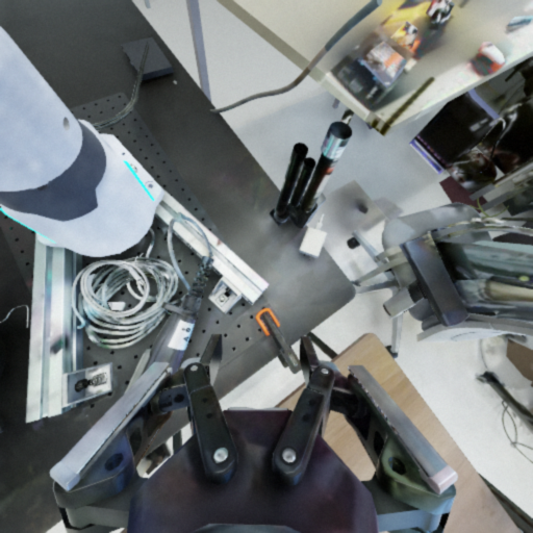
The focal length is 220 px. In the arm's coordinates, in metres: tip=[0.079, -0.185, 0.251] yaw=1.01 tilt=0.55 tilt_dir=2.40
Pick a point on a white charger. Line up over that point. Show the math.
White charger: pixel (314, 244)
Spot straight below the gripper: (251, 336)
Offset right in the image ≈ 0.112 m
Offset up in the image ≈ 0.164 m
Image right, in the arm's axes = (cos(yaw), sin(yaw)) = (cos(1.01), sin(1.01)) = (0.532, 0.847)
Image up, in the arm's axes = (-sin(yaw), cos(yaw)) = (-0.847, 0.532)
Move = offset right × image right + offset up × image up = 0.112 × (0.532, 0.847) + 0.164 × (-0.847, 0.532) = (-0.079, 0.182) m
Goal = tip + move = (0.079, -0.185) + (-0.079, 0.182) = (0.000, -0.003) m
Length of the move = √((-0.079)² + 0.182²) = 0.198 m
Lined up before the move (within 0.02 m)? 0.198 ≥ 0.02, so no
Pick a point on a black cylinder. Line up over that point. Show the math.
Black cylinder: pixel (166, 346)
Spot straight below the gripper: (251, 336)
Offset right in the image ≈ -0.118 m
Offset up in the image ≈ -0.011 m
Image right, in the arm's axes = (cos(yaw), sin(yaw)) = (cos(1.01), sin(1.01)) = (0.532, 0.847)
Image up, in the arm's axes = (-sin(yaw), cos(yaw)) = (-0.847, 0.532)
Move = offset right × image right + offset up × image up = -0.118 × (0.532, 0.847) + (-0.011) × (-0.847, 0.532) = (-0.053, -0.106) m
Goal = tip + move = (0.079, -0.185) + (-0.053, -0.106) = (0.026, -0.291) m
Length of the move = √((-0.053)² + (-0.106)²) = 0.119 m
Lined up before the move (within 0.02 m)? 0.119 ≥ 0.02, so no
